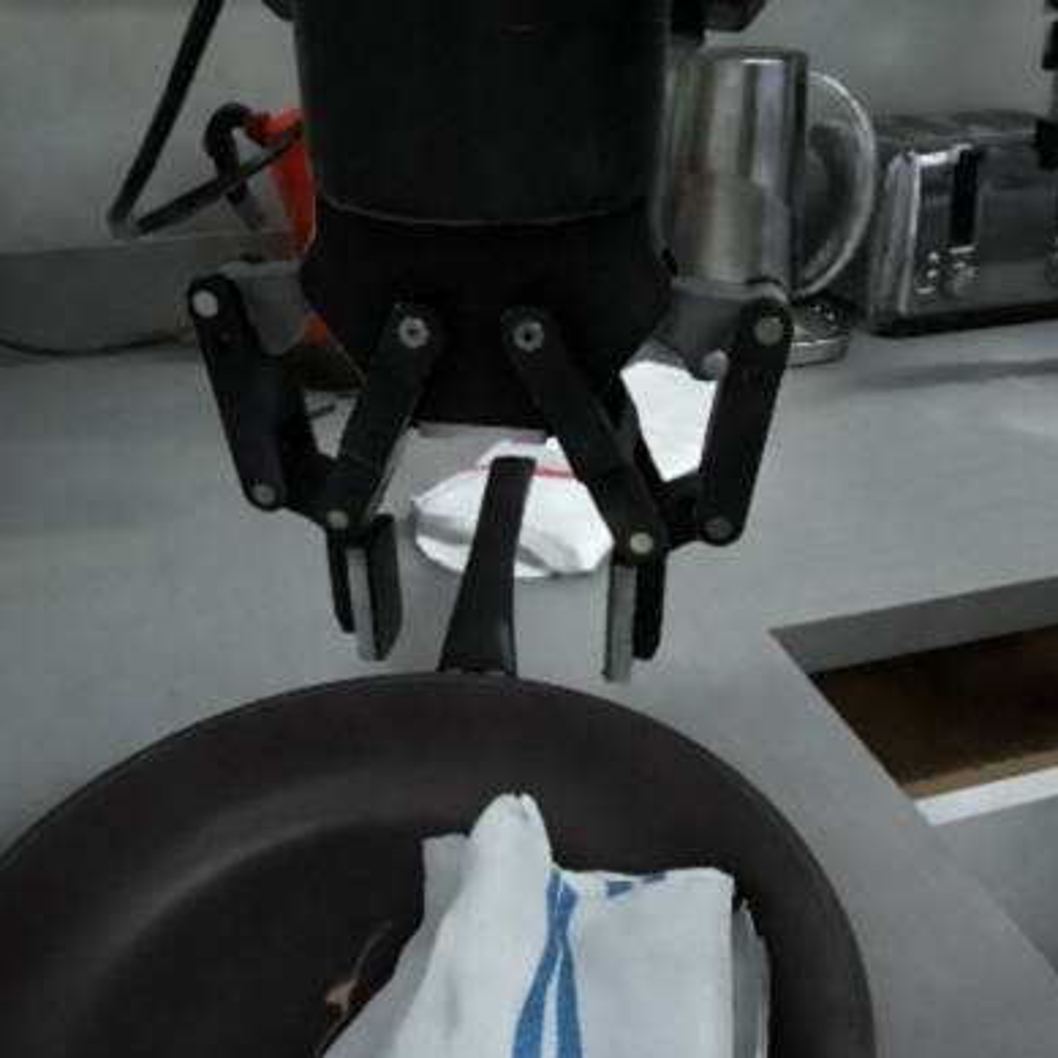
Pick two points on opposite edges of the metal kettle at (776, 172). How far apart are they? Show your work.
Physical size ≈ 19.3 cm
Endpoints: (666, 168), (878, 177)
Size in pixels = √((878 − 666)² + (177 − 168)²) = 212 px
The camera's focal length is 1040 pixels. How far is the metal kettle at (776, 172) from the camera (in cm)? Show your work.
Depth = focal length × physical size ÷ size in pixels = 1040 × 19.3 ÷ 212 = 94.7 cm
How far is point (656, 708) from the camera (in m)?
0.55
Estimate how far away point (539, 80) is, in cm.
18.3
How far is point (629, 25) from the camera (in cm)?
18.8
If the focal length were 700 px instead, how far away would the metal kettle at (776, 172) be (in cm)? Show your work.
Depth = focal length × physical size ÷ size in pixels = 700 × 19.3 ÷ 212 = 63.7 cm
